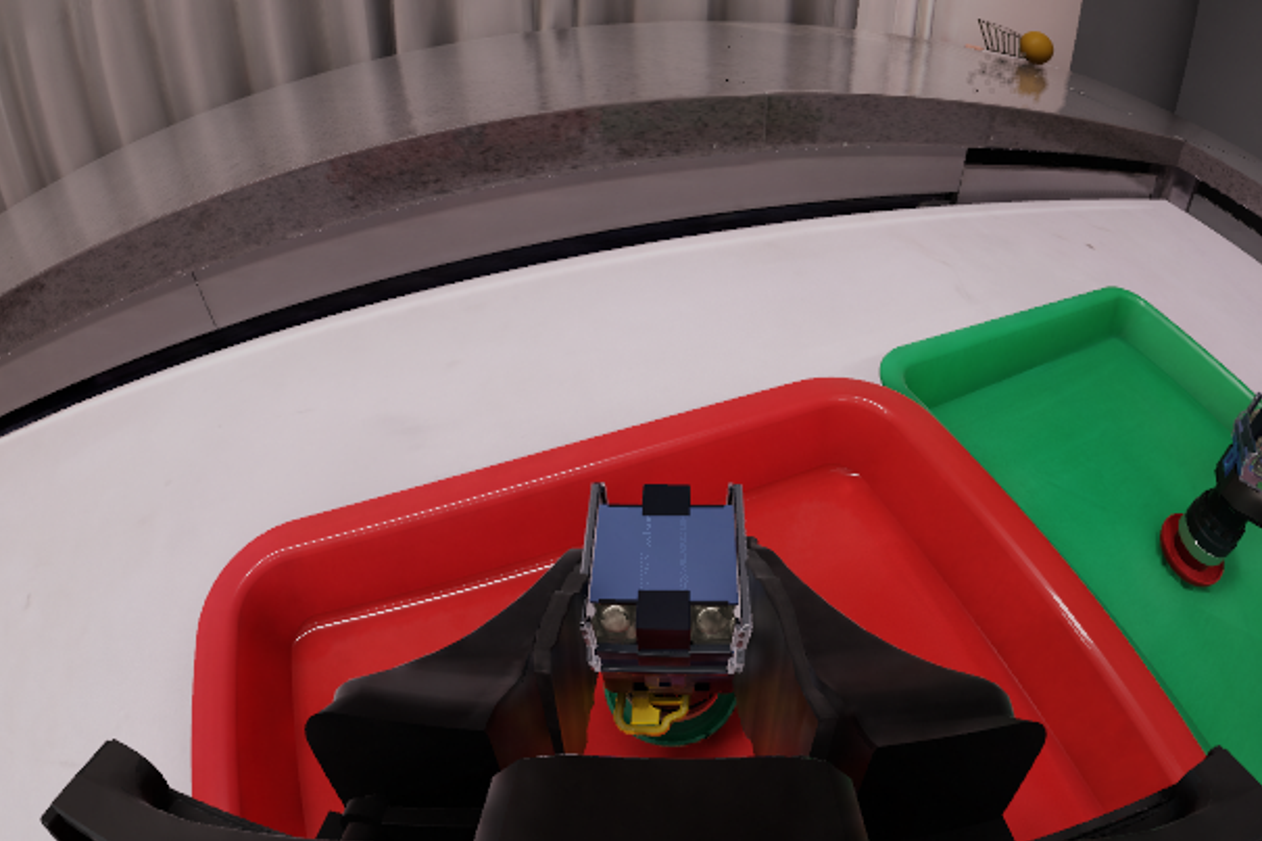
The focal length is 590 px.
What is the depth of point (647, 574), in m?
0.097
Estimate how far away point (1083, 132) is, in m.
0.427
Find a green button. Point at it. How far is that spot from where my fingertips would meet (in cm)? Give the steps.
Where the fingertips would meet: at (665, 576), depth: about 12.0 cm
Green button: at (670, 566), depth: about 9.8 cm
Forward = object depth - fingertip depth = 9.8 - 12.0 = -2.2 cm
Right of the fingertips: about 0.1 cm
Down from the fingertips: about -0.8 cm
Distance = sqrt(forward^2 + right^2 + down^2) = sqrt((-2.2)^2 + 0.1^2 + (-0.8)^2) = 2.3 cm
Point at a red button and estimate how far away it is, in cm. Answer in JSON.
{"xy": [1260, 472], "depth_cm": 12.7}
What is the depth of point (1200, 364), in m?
0.246
